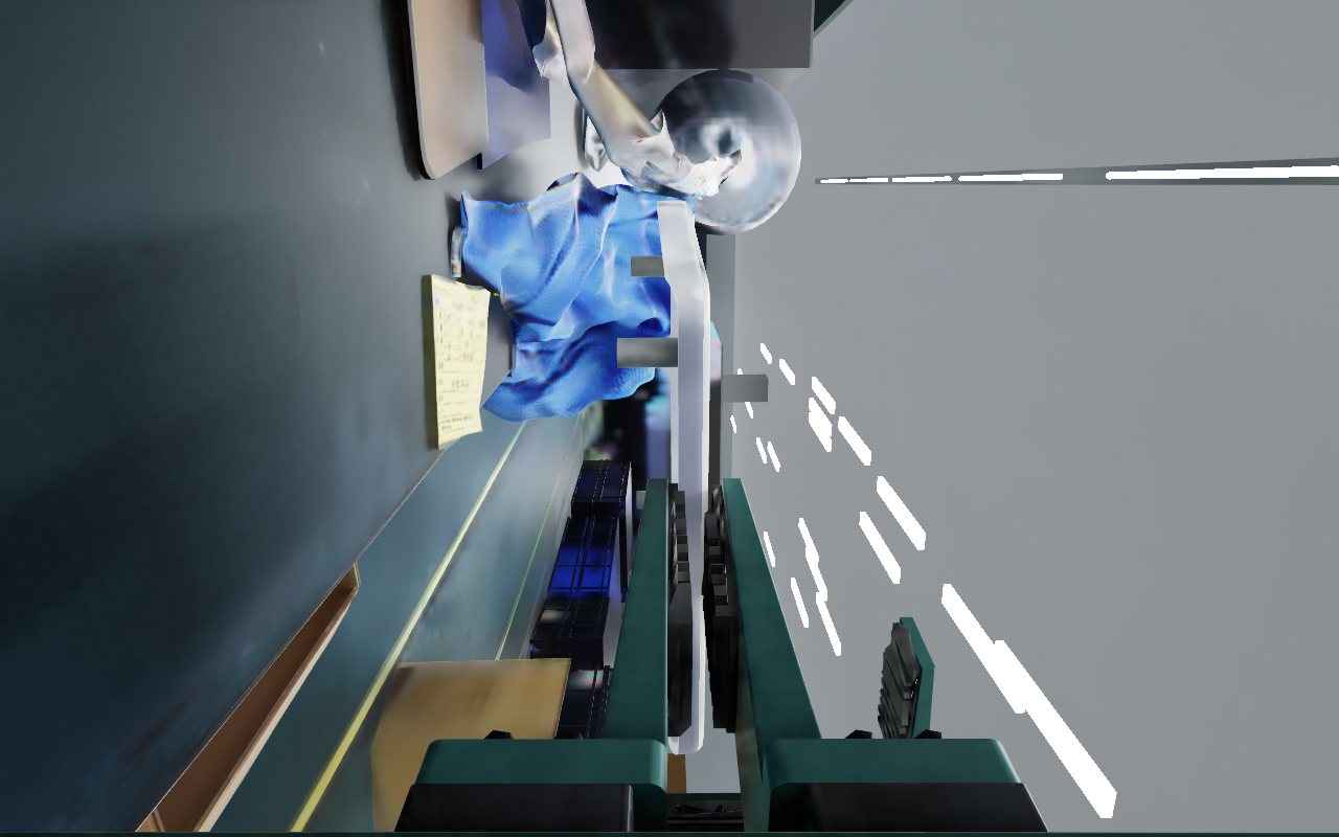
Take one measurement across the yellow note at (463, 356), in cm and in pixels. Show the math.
Actual size: about 10.6 cm
Opposite edges: (460, 282), (467, 434)
Size in the image = sqrt((467 - 460)^2 + (434 - 282)^2) = 152 px
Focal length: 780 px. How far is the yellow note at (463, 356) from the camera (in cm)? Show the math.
Depth = focal length * actual size / size in the image = 780 * 10.6 / 152 = 54.4 cm
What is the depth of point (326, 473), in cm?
33.4
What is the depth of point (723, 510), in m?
0.149
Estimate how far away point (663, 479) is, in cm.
15.9
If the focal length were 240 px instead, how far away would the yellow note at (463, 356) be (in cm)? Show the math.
Depth = focal length * actual size / size in the image = 240 * 10.6 / 152 = 16.7 cm
